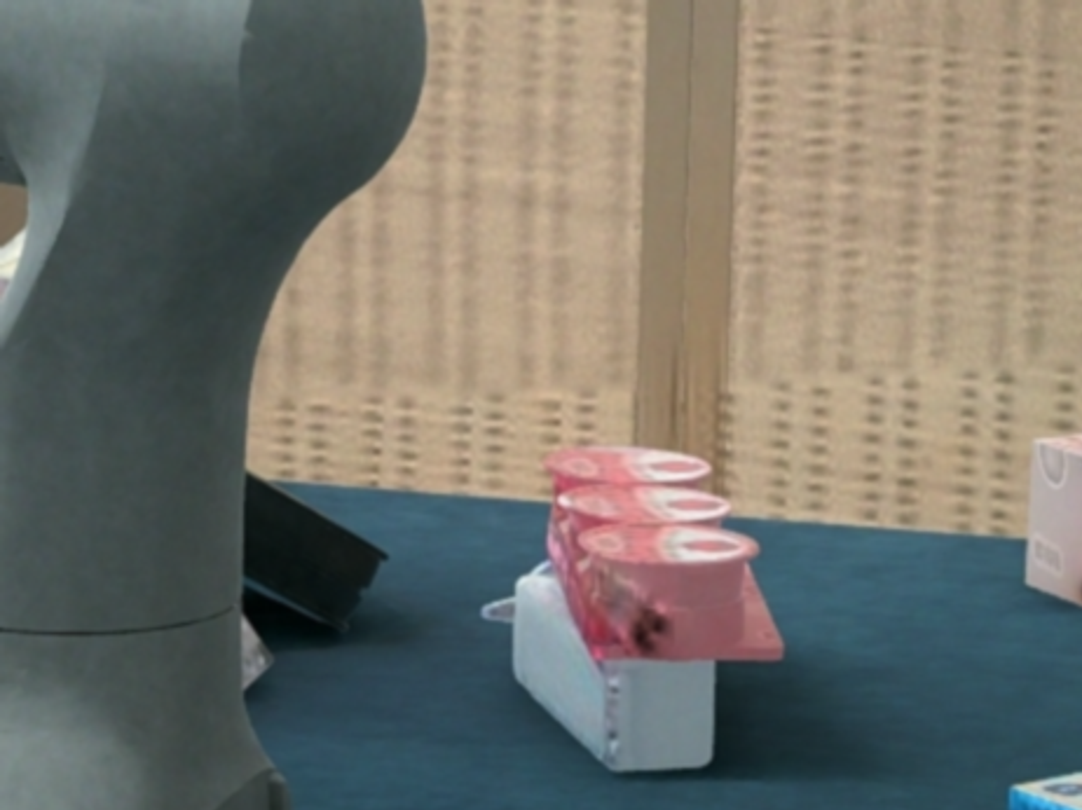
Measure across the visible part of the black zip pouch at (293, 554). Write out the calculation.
Actual size ≈ 4.3 cm
Endpoints: (270, 596), (318, 512)
Apparent size = sqrt((318 - 270)^2 + (596 - 512)^2) = 97 px
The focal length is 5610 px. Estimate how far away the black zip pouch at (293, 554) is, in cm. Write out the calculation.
Depth = focal length * actual size / apparent size = 5610 * 4.3 / 97 = 248.7 cm
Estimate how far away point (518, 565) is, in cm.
256.6
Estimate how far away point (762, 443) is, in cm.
339.9
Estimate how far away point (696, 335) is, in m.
3.405
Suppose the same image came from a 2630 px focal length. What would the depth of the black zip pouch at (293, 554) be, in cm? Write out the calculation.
Depth = focal length * actual size / apparent size = 2630 * 4.3 / 97 = 116.6 cm
